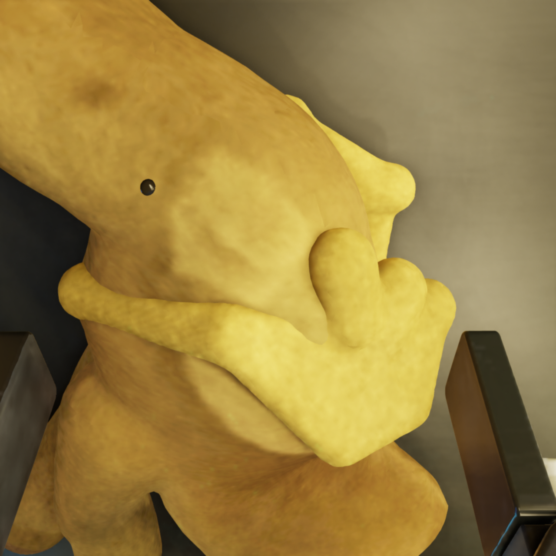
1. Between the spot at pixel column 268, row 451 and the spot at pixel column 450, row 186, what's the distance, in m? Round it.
0.09 meters
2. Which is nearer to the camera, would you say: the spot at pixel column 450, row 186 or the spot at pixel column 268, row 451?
the spot at pixel column 268, row 451
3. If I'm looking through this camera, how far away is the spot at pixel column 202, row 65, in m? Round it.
0.11 meters
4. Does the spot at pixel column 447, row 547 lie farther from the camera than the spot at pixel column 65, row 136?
yes
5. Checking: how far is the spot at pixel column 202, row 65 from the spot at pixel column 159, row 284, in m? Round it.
0.04 meters
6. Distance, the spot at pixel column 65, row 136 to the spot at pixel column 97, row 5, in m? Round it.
0.02 meters
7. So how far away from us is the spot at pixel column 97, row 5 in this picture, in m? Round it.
0.10 meters
